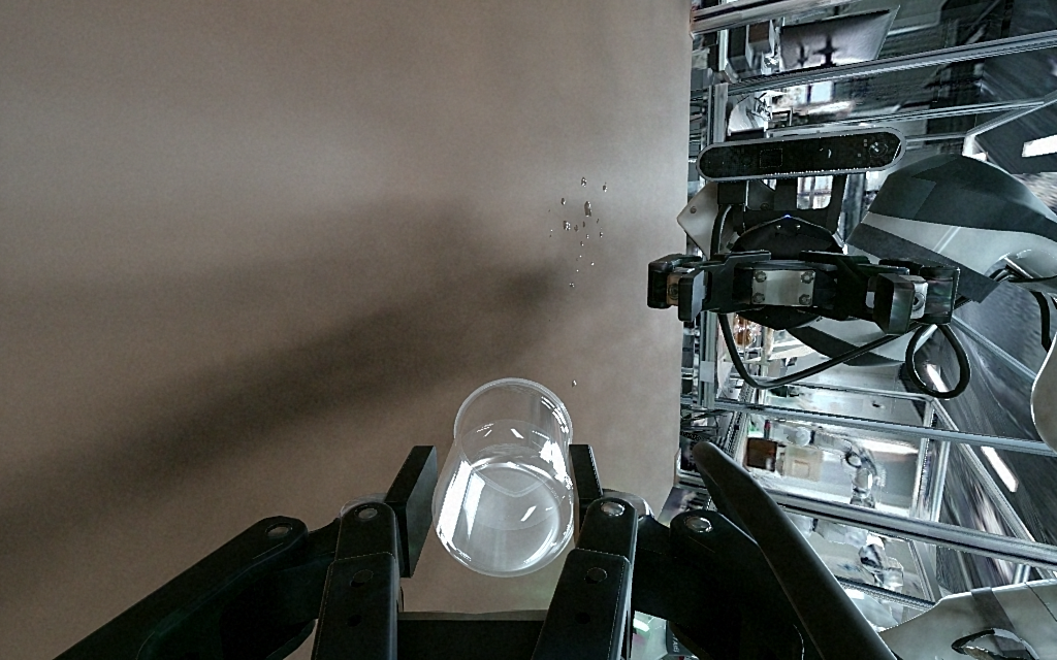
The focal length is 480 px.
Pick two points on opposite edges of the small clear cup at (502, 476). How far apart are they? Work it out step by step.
True size ≈ 7.2 cm
Endpoints: (502, 378), (502, 577)
Size in the image = 577 − 378 = 199 px
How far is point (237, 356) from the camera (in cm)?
25.6
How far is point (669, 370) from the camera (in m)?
1.196
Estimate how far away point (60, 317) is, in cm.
19.3
